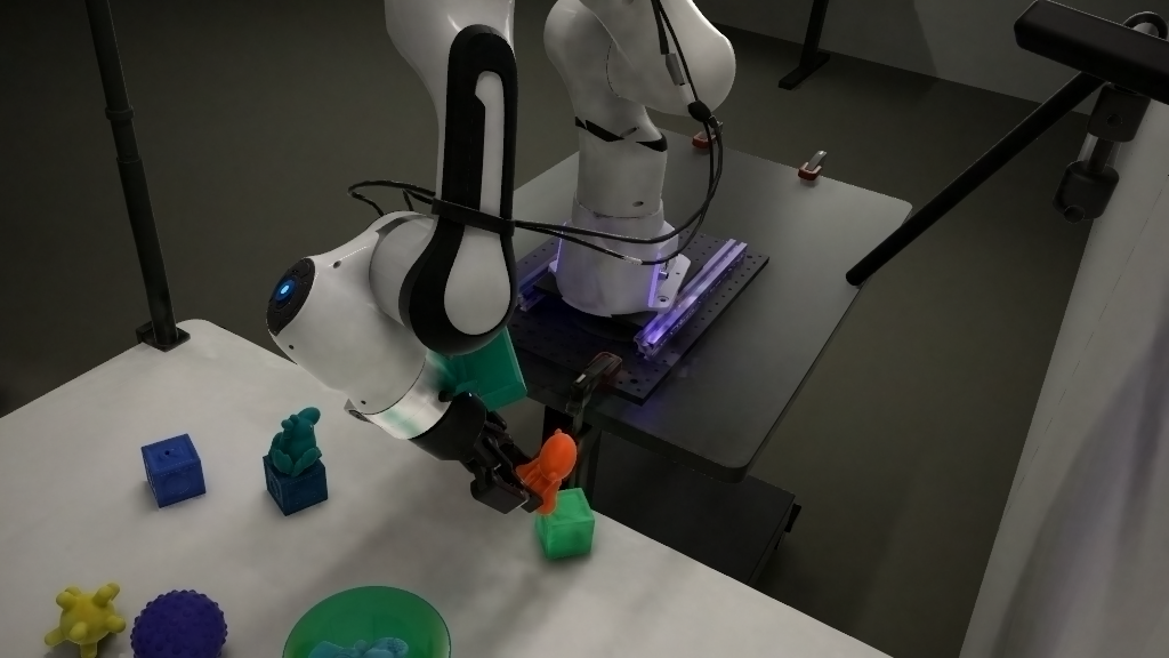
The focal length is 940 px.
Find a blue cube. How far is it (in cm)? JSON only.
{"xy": [177, 480], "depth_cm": 107.9}
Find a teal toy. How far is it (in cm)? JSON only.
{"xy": [299, 427], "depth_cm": 106.3}
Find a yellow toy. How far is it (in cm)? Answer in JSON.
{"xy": [85, 622], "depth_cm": 89.8}
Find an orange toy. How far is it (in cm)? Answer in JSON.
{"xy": [550, 472], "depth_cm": 95.6}
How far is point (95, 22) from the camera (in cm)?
108.1
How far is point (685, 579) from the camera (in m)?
1.07
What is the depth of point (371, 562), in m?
1.05
